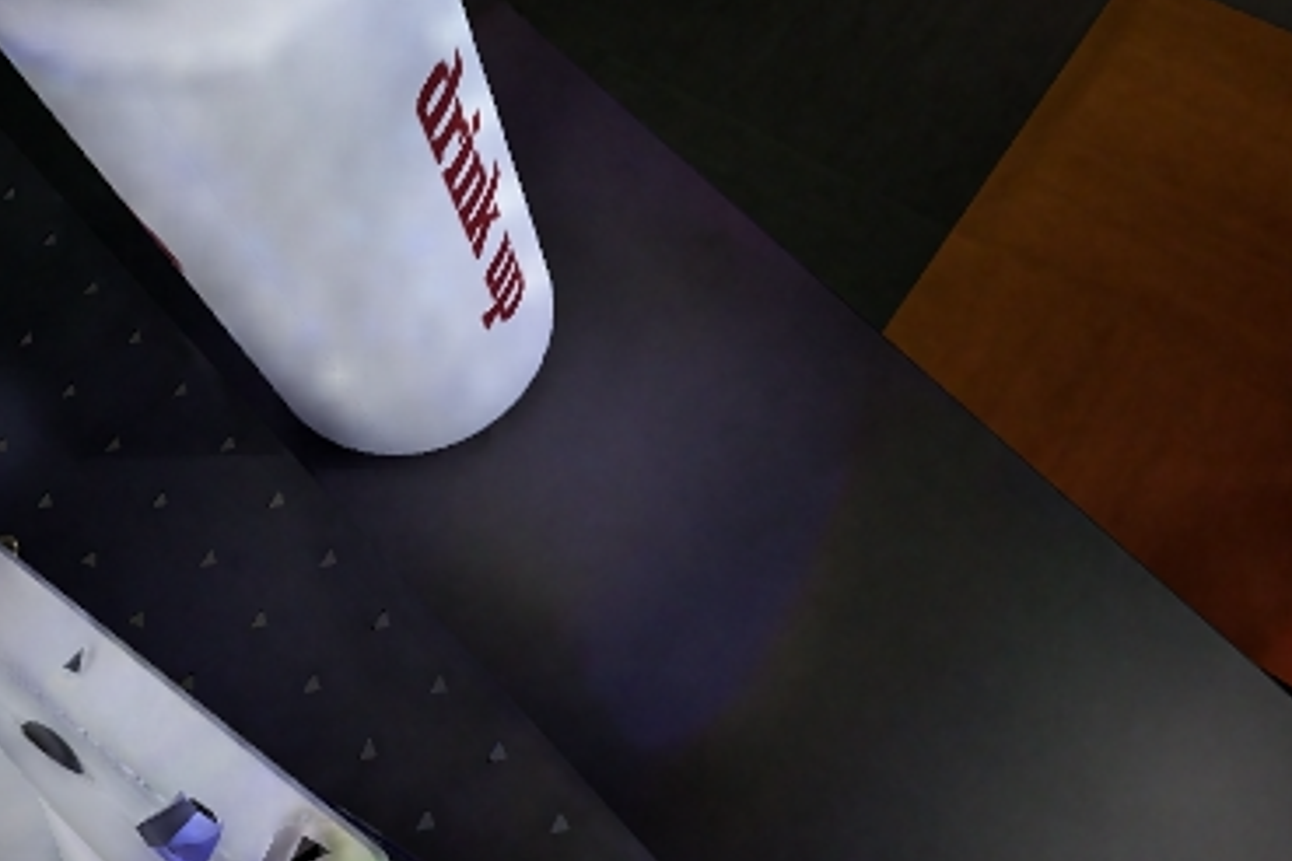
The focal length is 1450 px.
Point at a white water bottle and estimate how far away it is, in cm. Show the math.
Position in the image: (292, 208)
Endpoints: (112, 188), (479, 61)
Size in the image = √((479 − 112)² + (188 − 61)²) = 388 px
True size ≈ 8.5 cm
Distance from the camera = focal length × true size / size in the image = 1450 × 8.5 / 388 = 31.8 cm
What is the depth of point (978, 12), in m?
1.543
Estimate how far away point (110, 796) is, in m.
0.325
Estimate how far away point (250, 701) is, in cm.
40.3
